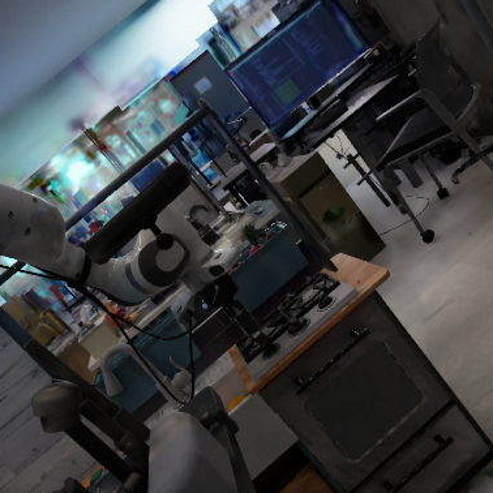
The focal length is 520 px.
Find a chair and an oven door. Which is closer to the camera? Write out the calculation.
Chair: pixel (434, 73), depth ≈ 212.8 cm
Oven door: pixel (356, 391), depth ≈ 115.8 cm
Comparison: 115.8 < 212.8
Answer: oven door
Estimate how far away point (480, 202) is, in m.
2.458
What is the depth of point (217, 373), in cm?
127.3
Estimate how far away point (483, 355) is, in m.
1.598
